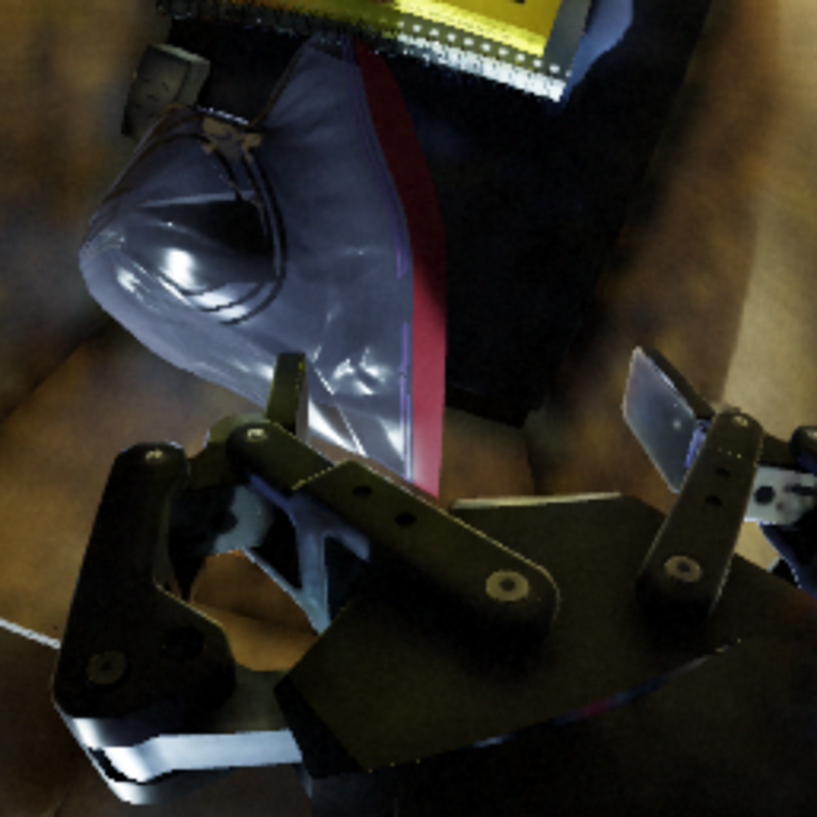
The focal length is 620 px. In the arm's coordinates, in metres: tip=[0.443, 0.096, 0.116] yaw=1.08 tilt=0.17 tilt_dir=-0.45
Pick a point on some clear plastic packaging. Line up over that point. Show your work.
Clear plastic packaging: at (351, 198)
Spot straight below the gripper: (415, 186)
Gap right in the picture: about -0.030 m
Gap up in the picture: about -0.007 m
Picture right, in the arm's axes = (cos(yaw), sin(yaw)) = (cos(1.08), sin(1.08)) = (0.471, 0.882)
Picture up, in the arm's axes = (-sin(yaw), cos(yaw)) = (-0.882, 0.471)
Move = gap right * picture right + gap up * picture up = -0.030 * (0.471, 0.882) + (-0.007) * (-0.882, 0.471) = (-0.008, -0.030) m
Goal = tip + move = (0.443, 0.096) + (-0.008, -0.030) = (0.435, 0.066) m
Length of the move = sqrt((-0.008)^2 + (-0.030)^2) = 0.031 m
Lined up before the move (within 0.02 m)? 0.031 >= 0.02, so no
